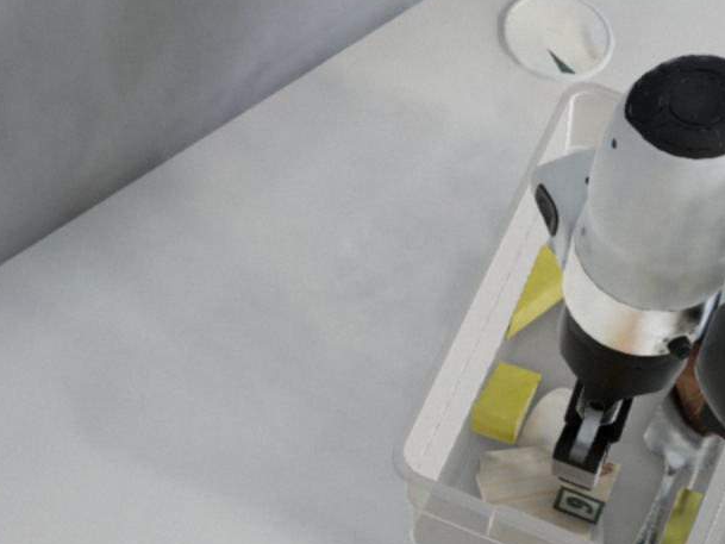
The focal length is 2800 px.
Operator: Need depth of the yellow brick near (682,505) from the camera.
(A) 8.2 ft (B) 3.9 ft (C) 11.8 ft (D) 5.7 ft
Robot: D
Operator: Let me know the depth of the yellow block near (508,400).
(A) 5.8 ft (B) 2.9 ft
Robot: A
Operator: Between the yellow block near (508,400) and the metal utensil near (686,446), how far is it, in feet?
Robot: 0.4 ft
